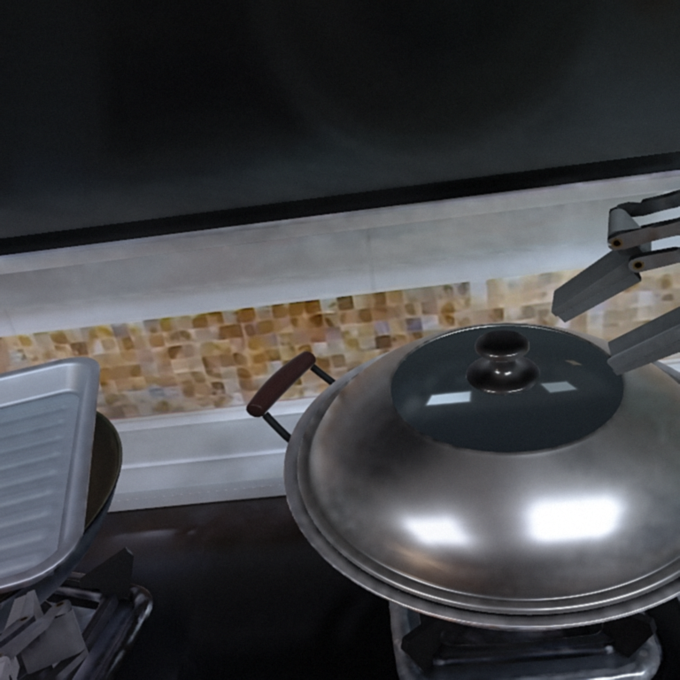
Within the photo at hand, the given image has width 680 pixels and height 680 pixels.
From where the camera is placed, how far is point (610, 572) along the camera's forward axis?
483mm

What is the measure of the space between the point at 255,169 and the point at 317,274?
0.694 feet

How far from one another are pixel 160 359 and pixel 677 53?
25.71 inches

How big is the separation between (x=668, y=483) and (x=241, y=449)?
57.8 cm

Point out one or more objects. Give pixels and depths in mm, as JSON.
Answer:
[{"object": "pan support", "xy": [428, 653], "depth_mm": 627}, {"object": "pot lid", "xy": [478, 448], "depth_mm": 531}]

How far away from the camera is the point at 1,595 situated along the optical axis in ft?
2.274

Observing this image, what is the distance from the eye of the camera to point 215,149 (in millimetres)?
624

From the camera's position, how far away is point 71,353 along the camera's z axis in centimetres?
90.6

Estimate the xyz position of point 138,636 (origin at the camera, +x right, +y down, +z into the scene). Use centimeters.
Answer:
(-20.1, 29.6, 71.4)

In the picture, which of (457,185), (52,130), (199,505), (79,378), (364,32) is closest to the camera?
(364,32)

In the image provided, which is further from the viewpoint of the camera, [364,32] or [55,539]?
[55,539]

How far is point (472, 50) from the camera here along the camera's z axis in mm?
532

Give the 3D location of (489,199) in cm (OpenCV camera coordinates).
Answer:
(15.3, -14.4, 73.2)

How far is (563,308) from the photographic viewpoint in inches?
17.77

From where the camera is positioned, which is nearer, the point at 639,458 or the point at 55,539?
the point at 639,458

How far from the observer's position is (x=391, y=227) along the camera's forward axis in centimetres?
81.9

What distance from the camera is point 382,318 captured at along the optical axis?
2.879ft

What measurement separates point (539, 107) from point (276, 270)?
1.186 ft
